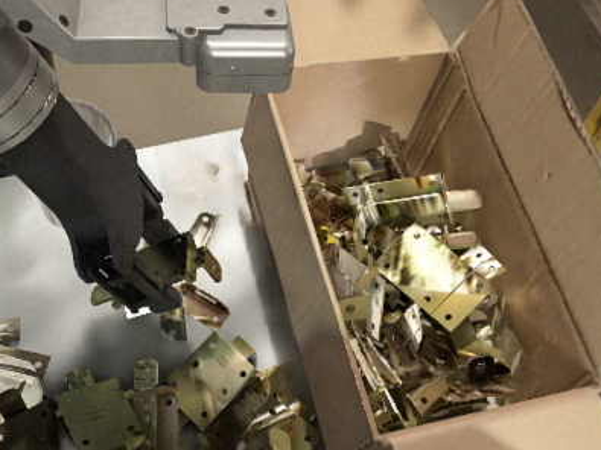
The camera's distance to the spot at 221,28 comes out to 35 cm.
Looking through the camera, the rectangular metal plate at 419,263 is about 52 cm away.
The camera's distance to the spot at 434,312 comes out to 50 cm.
